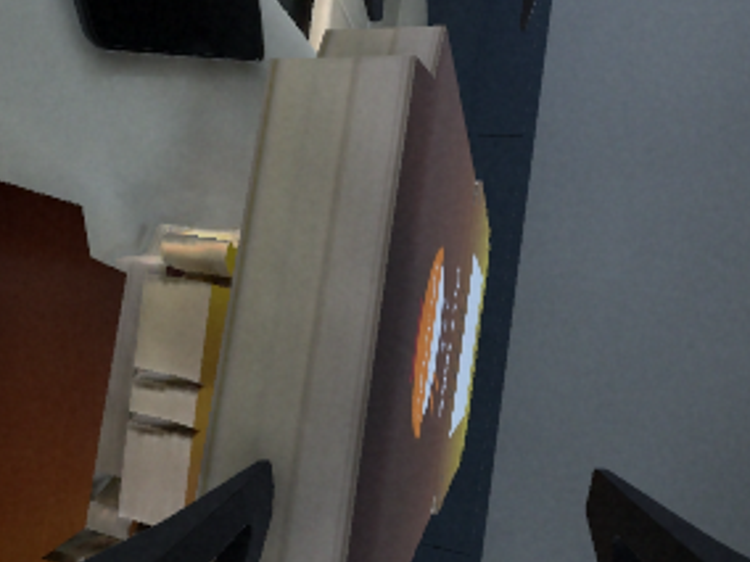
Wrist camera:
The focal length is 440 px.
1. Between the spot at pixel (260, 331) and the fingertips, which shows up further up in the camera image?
the spot at pixel (260, 331)
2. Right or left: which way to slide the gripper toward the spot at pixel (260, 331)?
left
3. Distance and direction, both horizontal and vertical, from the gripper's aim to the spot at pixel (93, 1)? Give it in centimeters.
17.9 centimetres to the left; 14.7 centimetres up
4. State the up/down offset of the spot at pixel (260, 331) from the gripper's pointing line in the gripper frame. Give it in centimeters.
3.3 centimetres up
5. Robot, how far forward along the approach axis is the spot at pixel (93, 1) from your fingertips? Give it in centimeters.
18.0 centimetres
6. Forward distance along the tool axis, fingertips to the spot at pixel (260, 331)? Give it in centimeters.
2.0 centimetres
